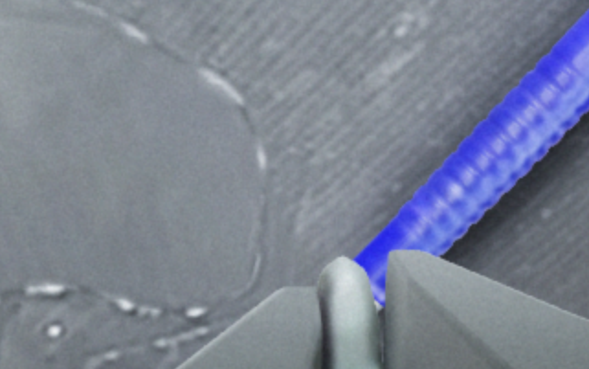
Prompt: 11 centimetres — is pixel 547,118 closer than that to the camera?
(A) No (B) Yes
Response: (A)

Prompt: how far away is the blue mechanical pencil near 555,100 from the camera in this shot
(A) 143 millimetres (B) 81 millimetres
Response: (A)

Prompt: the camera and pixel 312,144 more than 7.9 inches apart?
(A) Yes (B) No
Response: (B)

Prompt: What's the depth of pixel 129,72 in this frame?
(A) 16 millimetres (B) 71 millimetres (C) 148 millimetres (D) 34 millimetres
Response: (C)

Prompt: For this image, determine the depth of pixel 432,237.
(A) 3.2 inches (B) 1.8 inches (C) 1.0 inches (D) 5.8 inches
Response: (D)

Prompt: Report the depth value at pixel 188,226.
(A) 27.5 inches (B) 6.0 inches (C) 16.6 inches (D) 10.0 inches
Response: (B)

